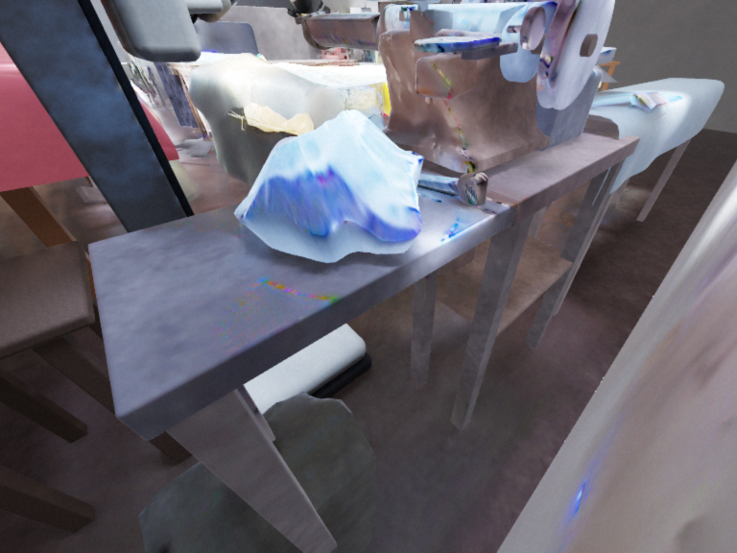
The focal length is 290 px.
distance camera point x=352, y=349
(in centimetres) A rough figure will do. Digits only.
Answer: 96
Answer this for the image: the crumpled plastic bag at pixel x=365, y=178 closer to the camera than point x=185, y=38? Yes or no?
Answer: Yes
Let me know the depth of point x=290, y=6. (in centimetres) A rough figure will do. Digits only.
Answer: 94
Measure point x=15, y=105 to the crumpled plastic bag at pixel x=365, y=178, straight line. (in centimetres) A rough figure will do. Digits only.
Answer: 86
Tell me if point x=237, y=120 is beyond 240 centimetres from the camera. Yes or no?
Answer: No
What's the depth of point x=11, y=272 in this frame (centimetres)? A rough figure will do. Digits only.
Answer: 74
Could you figure out which of point x=15, y=105 and point x=379, y=125 is farther away?
Answer: point x=379, y=125
